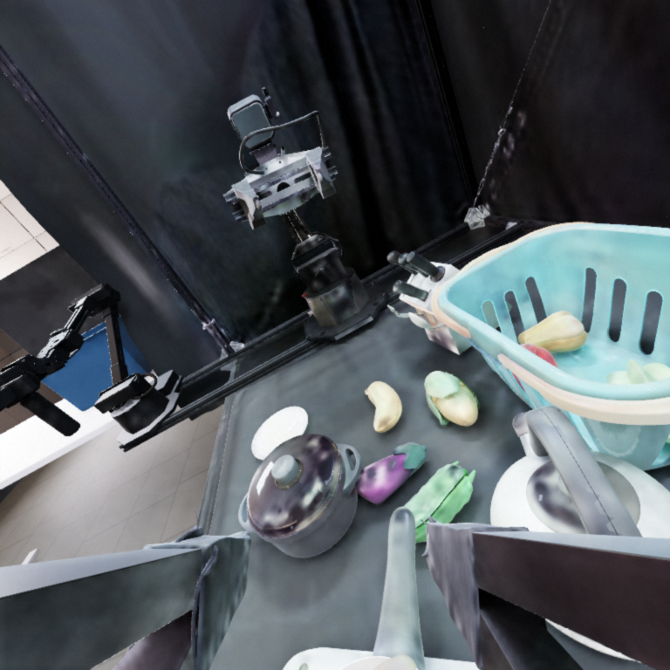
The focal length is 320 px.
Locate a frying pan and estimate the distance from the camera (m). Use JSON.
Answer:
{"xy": [399, 624], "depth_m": 0.199}

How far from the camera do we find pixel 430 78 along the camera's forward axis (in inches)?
27.60

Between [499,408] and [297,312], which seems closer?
[499,408]

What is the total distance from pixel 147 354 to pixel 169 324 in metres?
0.118

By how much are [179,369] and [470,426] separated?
821 mm

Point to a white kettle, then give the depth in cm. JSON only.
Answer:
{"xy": [536, 429], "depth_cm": 19.8}

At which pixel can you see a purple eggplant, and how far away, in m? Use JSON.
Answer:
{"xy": [376, 475], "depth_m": 0.328}

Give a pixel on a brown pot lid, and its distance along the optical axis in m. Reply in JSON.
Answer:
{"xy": [310, 463], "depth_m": 0.335}

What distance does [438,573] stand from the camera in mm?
80

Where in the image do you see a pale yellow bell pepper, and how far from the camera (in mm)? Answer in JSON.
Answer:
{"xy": [560, 339], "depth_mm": 358}

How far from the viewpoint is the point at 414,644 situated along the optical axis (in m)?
0.190

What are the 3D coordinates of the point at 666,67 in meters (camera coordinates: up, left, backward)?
(0.301, -0.373, -0.357)

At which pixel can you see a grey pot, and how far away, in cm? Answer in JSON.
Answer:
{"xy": [342, 513], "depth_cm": 31.5}

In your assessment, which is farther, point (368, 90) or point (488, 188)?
point (488, 188)

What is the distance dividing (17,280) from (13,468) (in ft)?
2.430

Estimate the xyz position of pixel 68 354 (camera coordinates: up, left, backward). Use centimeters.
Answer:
(-3.8, 52.2, -62.1)

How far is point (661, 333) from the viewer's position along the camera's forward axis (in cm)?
30.1

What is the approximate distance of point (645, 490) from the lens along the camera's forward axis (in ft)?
0.639

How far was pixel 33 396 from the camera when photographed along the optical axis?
20.55 inches

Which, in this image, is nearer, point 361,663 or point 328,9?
point 361,663

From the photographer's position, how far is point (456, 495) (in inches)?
11.09

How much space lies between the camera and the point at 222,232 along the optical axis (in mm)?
757

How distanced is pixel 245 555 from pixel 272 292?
31.23 inches
